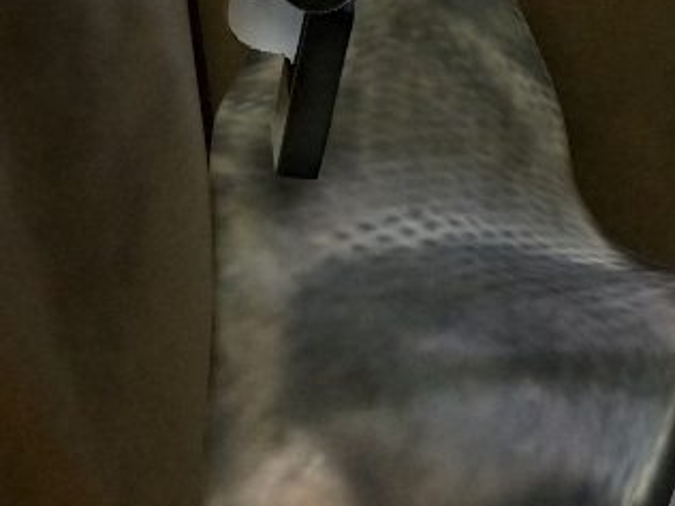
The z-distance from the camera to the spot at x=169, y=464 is 208 millimeters.
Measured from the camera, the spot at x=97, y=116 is 200 millimeters away.
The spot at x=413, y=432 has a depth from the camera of 171 millimeters.
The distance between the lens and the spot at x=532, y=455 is 168 millimeters.
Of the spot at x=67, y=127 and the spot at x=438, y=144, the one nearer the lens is the spot at x=67, y=127.
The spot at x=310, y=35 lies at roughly 208 millimeters from the camera.
